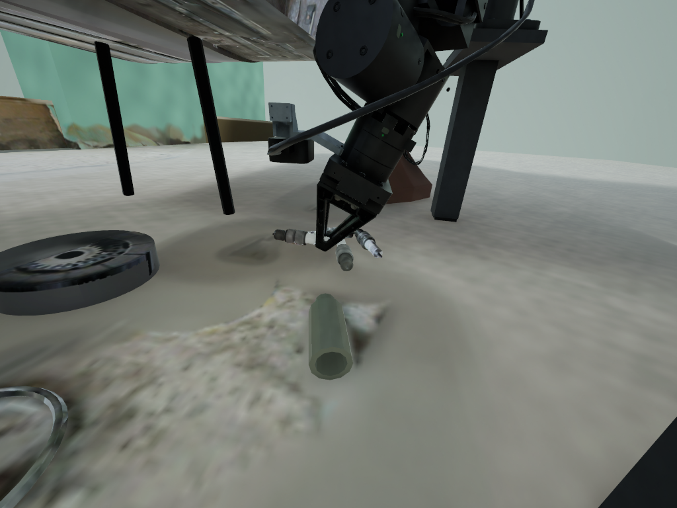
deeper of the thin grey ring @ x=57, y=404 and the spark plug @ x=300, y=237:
The spark plug
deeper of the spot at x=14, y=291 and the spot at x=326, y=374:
The spot at x=14, y=291
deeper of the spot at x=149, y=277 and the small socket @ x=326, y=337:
The spot at x=149, y=277
